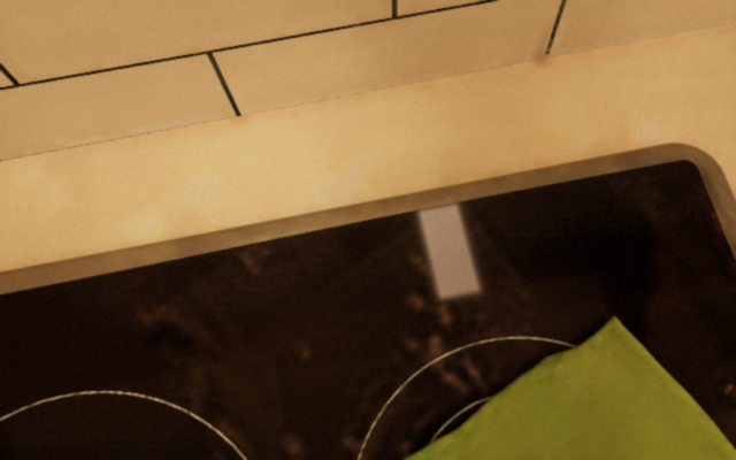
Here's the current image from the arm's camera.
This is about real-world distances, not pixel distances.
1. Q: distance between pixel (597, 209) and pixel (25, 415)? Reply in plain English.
Straight-line distance, pixel (597, 209) to pixel (25, 415): 6.6 inches.
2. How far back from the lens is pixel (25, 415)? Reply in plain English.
Pixel (25, 415) lies at roughly 6.4 inches from the camera.
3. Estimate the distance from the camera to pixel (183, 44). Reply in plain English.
Relative to the camera, pixel (183, 44) sits at a depth of 6.2 inches.
